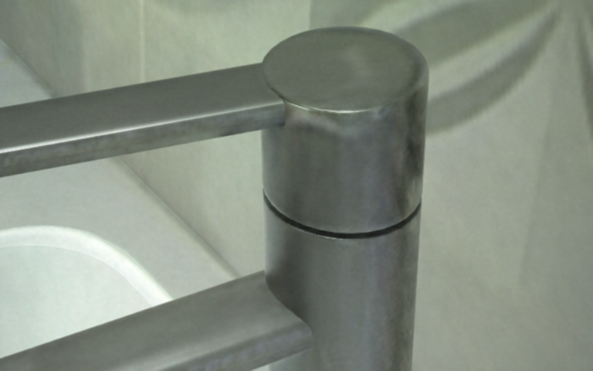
(1) Which of the spot at (82,342) or the spot at (47,308) is the shorter distance from the camera? Answer in a sentence.
Solution: For the spot at (82,342) versus the spot at (47,308), closer to the camera is the spot at (82,342).
(2) From this vantage point, how far off is the grey tap at pixel (333,98) in meters? Answer in a sentence.
Solution: The distance between the lens and the grey tap at pixel (333,98) is 0.324m.
(3) Tell me how far into the scene the spot at (299,131) sits, measured from the camera. I need it in meters. Answer in a sentence.
Solution: In camera coordinates, the spot at (299,131) has a depth of 0.326m.
(4) what is distance of the spot at (238,75) to the camera
I need it in meters. Answer in a sentence.
Solution: The image puts the spot at (238,75) at a depth of 0.334m.
(5) Measure the spot at (93,347) to the grey tap at pixel (333,98), straight line. I need it in meters. Answer in a sentence.
Solution: The spot at (93,347) and the grey tap at pixel (333,98) are 0.091m apart.
(6) Find the distance between the spot at (245,83) and the camera. I need it in meters. Answer in a sentence.
Solution: Seen from the camera, the spot at (245,83) lies at a depth of 0.331m.
